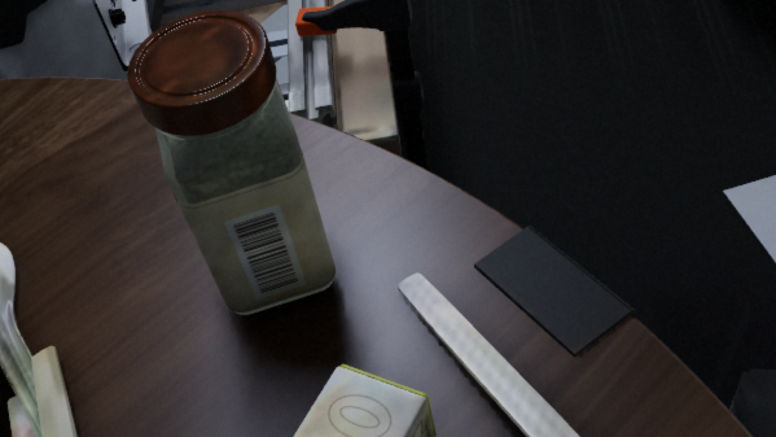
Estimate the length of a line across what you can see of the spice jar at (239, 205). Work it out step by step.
Actual span: about 4.2 cm
Endpoints: (188, 224), (310, 180)
Span in the image = sqrt((310 - 188)^2 + (224 - 180)^2) = 130 px
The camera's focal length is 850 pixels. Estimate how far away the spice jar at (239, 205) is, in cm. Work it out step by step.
Distance = focal length * actual span / span in the image = 850 * 4.2 / 130 = 27.5 cm
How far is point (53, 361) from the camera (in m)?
0.316
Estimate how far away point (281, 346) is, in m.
0.308
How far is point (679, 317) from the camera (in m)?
1.404
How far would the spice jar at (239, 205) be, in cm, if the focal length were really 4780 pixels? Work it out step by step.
Distance = focal length * actual span / span in the image = 4780 * 4.2 / 130 = 154.4 cm
